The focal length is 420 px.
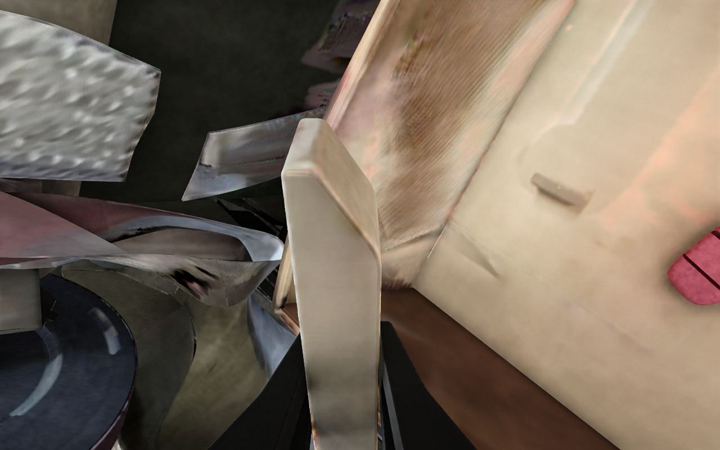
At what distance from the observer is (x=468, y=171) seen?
27.2cm

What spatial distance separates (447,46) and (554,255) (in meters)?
0.135

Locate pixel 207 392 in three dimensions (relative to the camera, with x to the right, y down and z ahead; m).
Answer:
(-0.224, 0.246, 0.611)

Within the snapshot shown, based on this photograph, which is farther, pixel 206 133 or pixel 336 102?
pixel 206 133

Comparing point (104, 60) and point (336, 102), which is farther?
point (104, 60)

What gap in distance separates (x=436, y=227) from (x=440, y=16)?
0.447ft

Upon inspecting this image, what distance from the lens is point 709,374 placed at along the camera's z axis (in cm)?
20.5

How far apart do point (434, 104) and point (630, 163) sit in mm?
111

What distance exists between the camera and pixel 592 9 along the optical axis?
0.772 feet

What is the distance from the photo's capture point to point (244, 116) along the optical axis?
0.408 meters

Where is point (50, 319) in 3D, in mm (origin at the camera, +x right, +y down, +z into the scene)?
(-239, 73, 322)

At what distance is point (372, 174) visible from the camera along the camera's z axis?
222mm

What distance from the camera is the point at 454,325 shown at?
0.904 feet

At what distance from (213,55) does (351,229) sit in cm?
33.6

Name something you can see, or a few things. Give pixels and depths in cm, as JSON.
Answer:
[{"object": "long twisted strip", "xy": [93, 234], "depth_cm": 24.1}, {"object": "beige flat bar", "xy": [336, 225], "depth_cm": 7.8}]

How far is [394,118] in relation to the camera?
8.25 inches

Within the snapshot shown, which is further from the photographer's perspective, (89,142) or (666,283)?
(89,142)

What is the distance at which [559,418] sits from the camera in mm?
229
